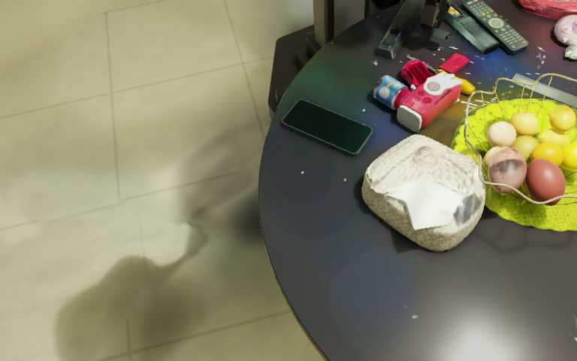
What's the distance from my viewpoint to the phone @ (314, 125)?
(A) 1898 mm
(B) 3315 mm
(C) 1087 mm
C
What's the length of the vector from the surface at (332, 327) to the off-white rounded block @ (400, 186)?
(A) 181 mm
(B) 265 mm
B
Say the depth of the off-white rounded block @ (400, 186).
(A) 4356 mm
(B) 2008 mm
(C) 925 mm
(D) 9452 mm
C
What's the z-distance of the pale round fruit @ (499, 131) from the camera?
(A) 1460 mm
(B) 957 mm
B
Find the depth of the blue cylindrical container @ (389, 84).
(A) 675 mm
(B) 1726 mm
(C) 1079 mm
C
